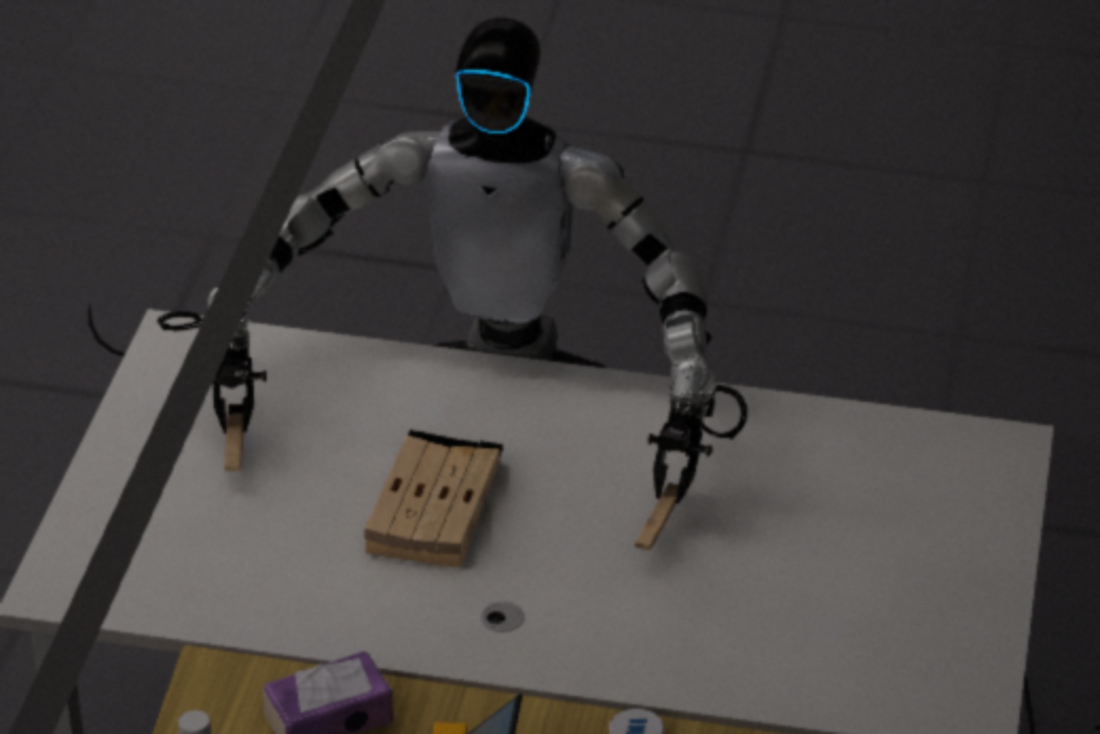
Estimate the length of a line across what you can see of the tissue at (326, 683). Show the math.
True size ≈ 9.4 cm
Edges: (298, 692), (365, 672)
Size in pixels = sqrt((365 - 298)^2 + (692 - 672)^2) = 70 px
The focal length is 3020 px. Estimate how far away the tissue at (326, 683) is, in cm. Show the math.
Depth = focal length * true size / size in pixels = 3020 * 9.4 / 70 = 405.5 cm
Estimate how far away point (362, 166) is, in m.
4.438
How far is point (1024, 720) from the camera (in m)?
5.102
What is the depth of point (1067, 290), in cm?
598.5
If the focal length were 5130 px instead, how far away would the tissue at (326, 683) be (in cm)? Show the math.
Depth = focal length * true size / size in pixels = 5130 * 9.4 / 70 = 688.9 cm
